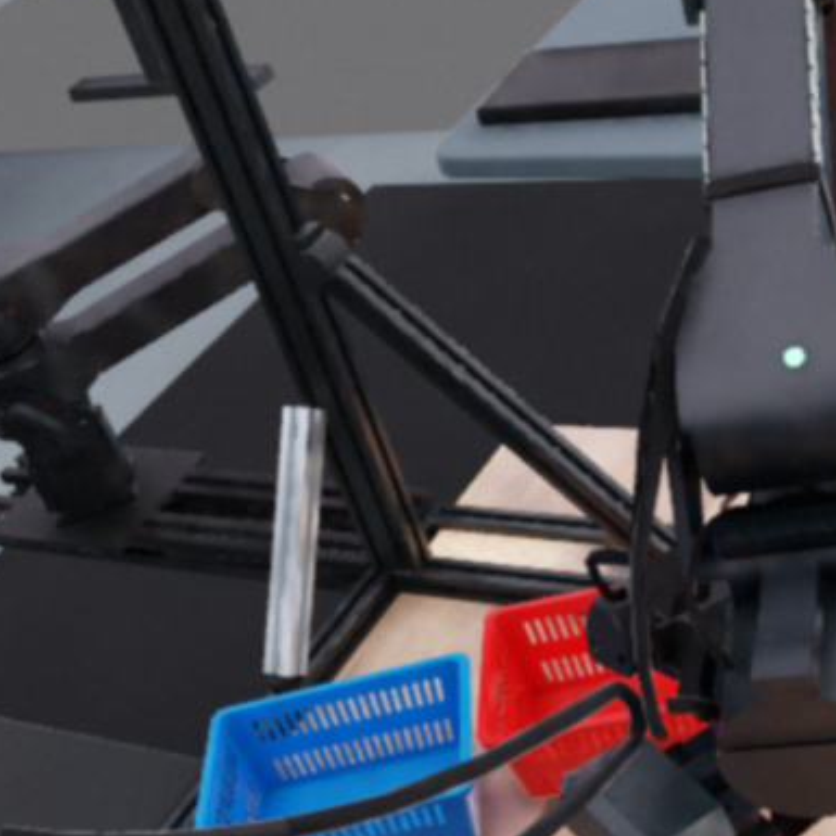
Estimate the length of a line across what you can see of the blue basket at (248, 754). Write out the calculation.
Real size ≈ 15.6 cm
Opposite edges: (202, 775), (471, 711)
Size in pixels = √((471 - 202)² + (775 - 711)²) = 277 px
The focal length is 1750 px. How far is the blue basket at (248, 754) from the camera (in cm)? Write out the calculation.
Depth = focal length × real size / size in pixels = 1750 × 15.6 / 277 = 98.6 cm
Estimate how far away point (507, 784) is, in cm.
99.1
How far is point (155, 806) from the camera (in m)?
1.047
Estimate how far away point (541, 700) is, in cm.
103.3
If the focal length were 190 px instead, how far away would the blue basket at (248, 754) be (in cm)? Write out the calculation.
Depth = focal length × real size / size in pixels = 190 × 15.6 / 277 = 10.7 cm
